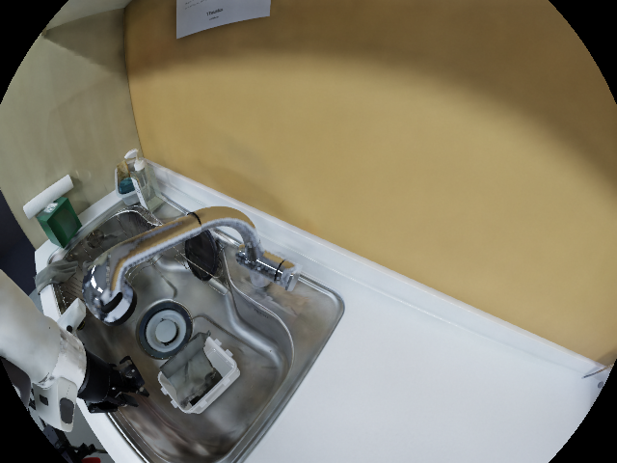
camera depth of the silver faucet lever handle at (287, 270): 383mm
shallower of the green tissue box at (67, 227) and the spot at pixel (397, 353): the spot at pixel (397, 353)
Distance (the green tissue box at (67, 227), the sink drain cover at (167, 331)): 496mm
the white paper towel roll at (56, 188) depth estimate: 422mm
